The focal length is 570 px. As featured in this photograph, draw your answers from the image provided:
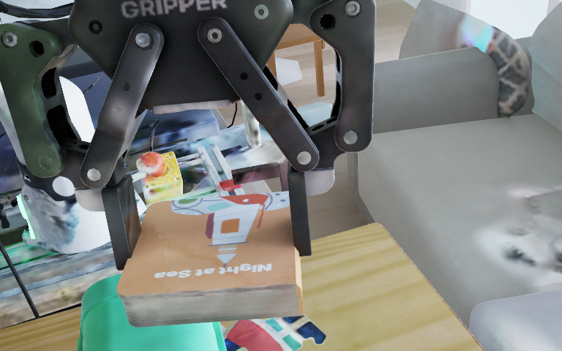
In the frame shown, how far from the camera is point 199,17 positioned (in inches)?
8.12

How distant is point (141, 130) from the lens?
110.9 centimetres

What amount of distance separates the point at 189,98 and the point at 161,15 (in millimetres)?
31

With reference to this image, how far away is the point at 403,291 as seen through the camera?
41.0 cm

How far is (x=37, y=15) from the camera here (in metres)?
0.297

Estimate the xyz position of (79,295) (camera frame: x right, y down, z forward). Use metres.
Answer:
(-0.296, 0.175, 0.836)

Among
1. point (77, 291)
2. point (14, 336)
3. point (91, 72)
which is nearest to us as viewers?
point (14, 336)

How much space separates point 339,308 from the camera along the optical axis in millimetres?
401

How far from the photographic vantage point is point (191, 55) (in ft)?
0.691

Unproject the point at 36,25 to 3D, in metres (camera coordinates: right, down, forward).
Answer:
(-0.092, -0.057, 0.215)

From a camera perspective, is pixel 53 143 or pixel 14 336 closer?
pixel 53 143

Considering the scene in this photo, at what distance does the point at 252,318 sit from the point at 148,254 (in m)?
0.053

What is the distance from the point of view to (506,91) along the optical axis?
1.813 metres

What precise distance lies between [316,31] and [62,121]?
11.4 cm

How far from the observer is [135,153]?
1037 mm

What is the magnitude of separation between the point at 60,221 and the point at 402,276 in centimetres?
56.3

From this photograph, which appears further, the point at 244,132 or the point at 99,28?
the point at 244,132

